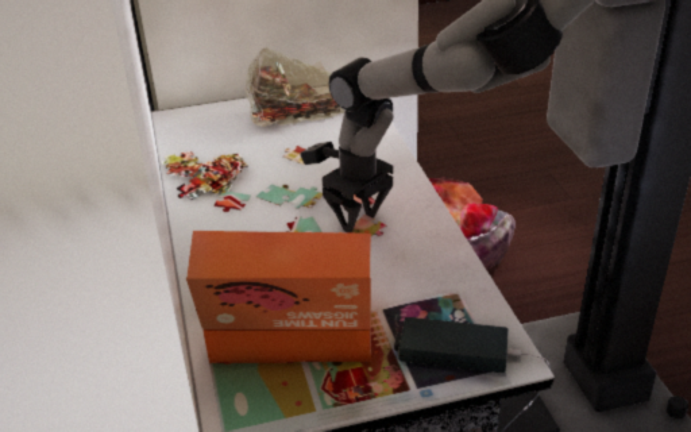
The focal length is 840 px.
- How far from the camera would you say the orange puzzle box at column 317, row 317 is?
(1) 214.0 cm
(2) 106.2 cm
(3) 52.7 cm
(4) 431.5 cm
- 2
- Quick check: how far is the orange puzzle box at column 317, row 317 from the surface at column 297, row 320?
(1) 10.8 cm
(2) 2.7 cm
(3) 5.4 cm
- 2
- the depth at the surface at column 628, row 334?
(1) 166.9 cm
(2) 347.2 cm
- 1
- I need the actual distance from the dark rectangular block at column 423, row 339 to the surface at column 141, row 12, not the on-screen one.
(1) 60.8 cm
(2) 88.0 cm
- 2
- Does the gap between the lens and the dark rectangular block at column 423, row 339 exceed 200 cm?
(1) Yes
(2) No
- 2
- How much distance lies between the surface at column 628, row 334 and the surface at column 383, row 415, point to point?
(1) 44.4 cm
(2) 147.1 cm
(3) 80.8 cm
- 3
